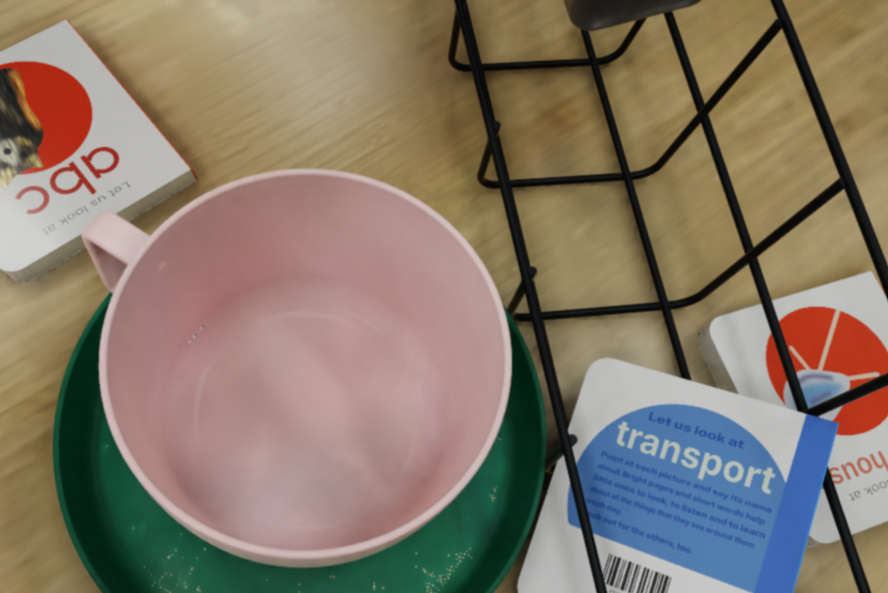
Input: Tell me how wide the pink cup seen at (312, 322) is.
a: 13 centimetres
b: 44 centimetres
c: 7 centimetres
d: 24 centimetres
Output: a
Input: Guess how far the black wire rack seen at (522, 253) is from the lens.
a: 23 centimetres
b: 33 centimetres
Output: b
Input: For the log: distance between the pink cup seen at (312, 322) and the black wire rack seen at (522, 253)?
a: 73 centimetres
b: 36 centimetres
c: 9 centimetres
d: 18 centimetres
Output: c
